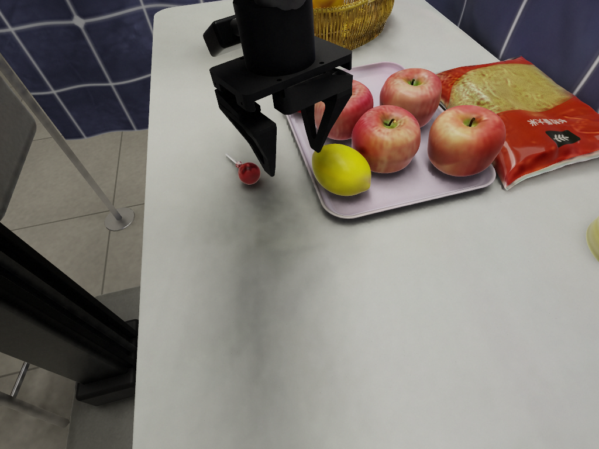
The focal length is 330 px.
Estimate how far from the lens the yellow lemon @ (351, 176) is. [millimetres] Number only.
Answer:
361
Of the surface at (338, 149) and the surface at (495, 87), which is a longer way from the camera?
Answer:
surface at (495, 87)
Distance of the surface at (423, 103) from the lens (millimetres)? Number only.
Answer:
416
